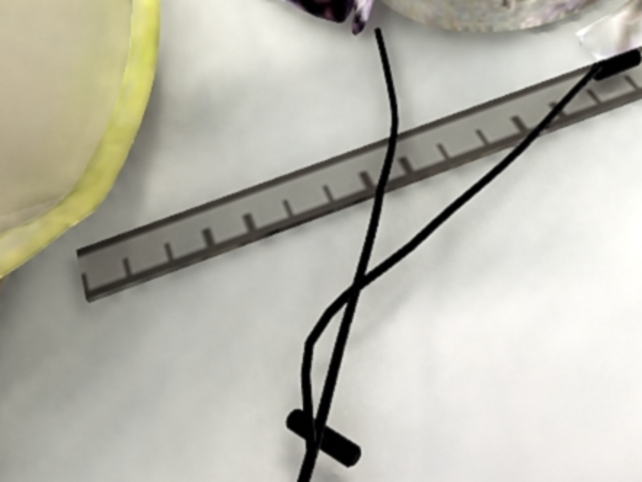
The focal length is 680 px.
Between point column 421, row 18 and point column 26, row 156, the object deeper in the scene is point column 421, row 18.
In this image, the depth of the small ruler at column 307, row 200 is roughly 17.9 cm.
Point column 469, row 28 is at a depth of 20.6 cm.
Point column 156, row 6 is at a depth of 20.6 cm.
